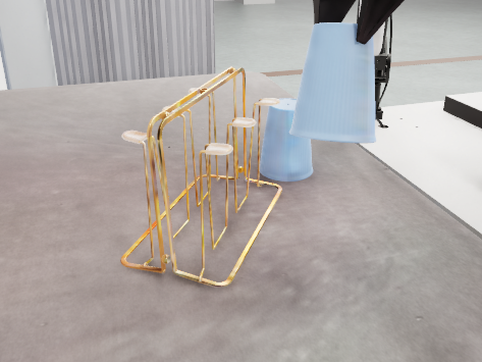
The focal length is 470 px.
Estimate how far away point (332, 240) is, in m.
0.562
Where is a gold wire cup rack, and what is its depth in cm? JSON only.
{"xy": [219, 148], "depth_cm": 45.9}
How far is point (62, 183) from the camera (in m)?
0.697
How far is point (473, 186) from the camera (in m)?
0.687
